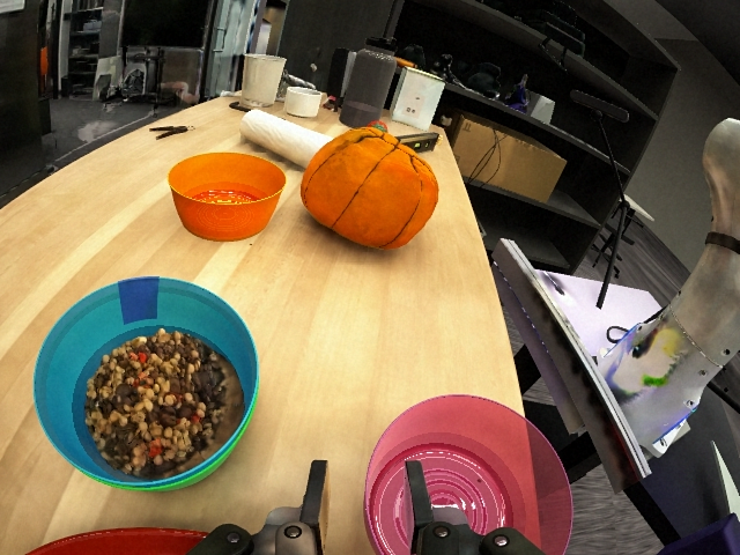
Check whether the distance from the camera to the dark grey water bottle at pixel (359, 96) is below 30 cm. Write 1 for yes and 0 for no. 0
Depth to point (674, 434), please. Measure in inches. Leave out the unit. 12.1
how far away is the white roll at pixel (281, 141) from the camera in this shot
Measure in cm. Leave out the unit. 44.9
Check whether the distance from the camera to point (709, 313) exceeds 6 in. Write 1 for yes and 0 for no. 1
